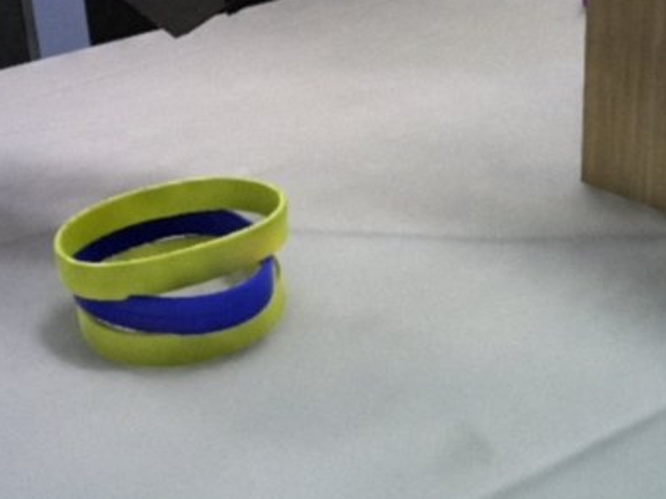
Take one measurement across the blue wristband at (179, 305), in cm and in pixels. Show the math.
True span ≈ 5.0 cm
Edge pixels: (105, 320), (273, 287)
Span in pixels = √((273 − 105)² + (320 − 287)²) = 171 px
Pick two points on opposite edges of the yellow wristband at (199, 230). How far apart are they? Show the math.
True span ≈ 7.1 cm
Edge pixels: (56, 262), (286, 211)
Span in pixels = √((286 − 56)² + (262 − 211)²) = 236 px
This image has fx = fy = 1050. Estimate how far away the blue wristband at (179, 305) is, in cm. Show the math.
Distance from the camera = focal length × true span / span in pixels = 1050 × 5.0 / 171 = 30.7 cm
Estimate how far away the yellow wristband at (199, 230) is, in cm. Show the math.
Distance from the camera = focal length × true span / span in pixels = 1050 × 7.1 / 236 = 31.6 cm
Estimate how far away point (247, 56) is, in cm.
62.9
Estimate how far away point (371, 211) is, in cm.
40.6
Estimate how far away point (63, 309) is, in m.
0.345
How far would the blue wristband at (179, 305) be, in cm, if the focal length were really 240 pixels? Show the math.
Distance from the camera = focal length × true span / span in pixels = 240 × 5.0 / 171 = 7.0 cm
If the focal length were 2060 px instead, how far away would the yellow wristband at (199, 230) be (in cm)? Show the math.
Distance from the camera = focal length × true span / span in pixels = 2060 × 7.1 / 236 = 62.0 cm
